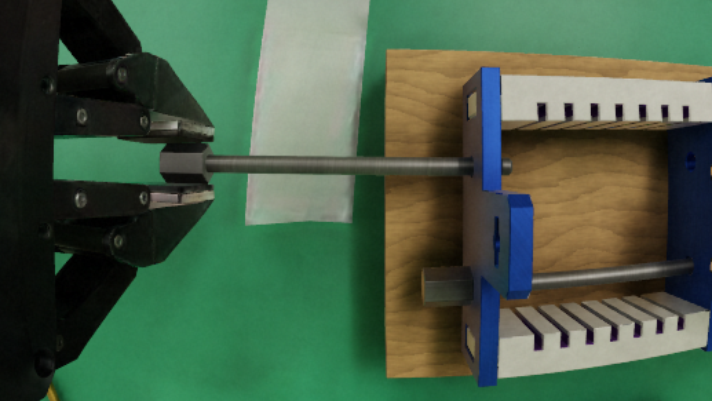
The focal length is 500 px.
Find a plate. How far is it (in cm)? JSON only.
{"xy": [493, 234], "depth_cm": 13.1}
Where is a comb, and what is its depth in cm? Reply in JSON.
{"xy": [683, 105], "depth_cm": 15.3}
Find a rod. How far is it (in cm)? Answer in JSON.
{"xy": [199, 160], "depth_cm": 15.2}
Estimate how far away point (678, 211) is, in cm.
17.8
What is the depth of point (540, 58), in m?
0.186
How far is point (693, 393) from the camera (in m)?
0.225
